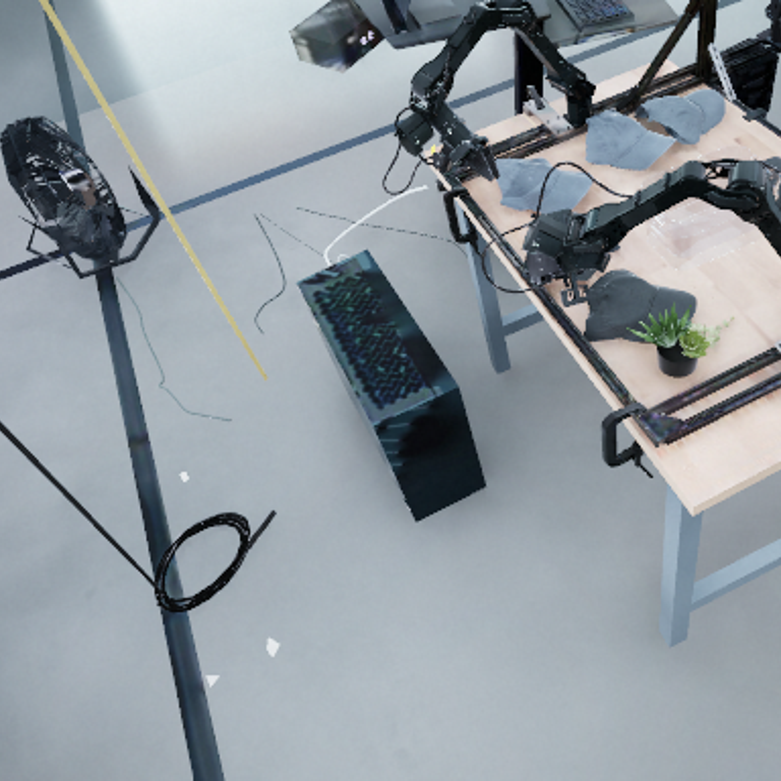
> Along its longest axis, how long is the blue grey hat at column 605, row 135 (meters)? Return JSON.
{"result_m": 0.20}
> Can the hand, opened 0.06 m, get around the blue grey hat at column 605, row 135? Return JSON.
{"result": false}
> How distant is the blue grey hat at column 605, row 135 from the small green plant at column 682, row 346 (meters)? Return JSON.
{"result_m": 0.73}
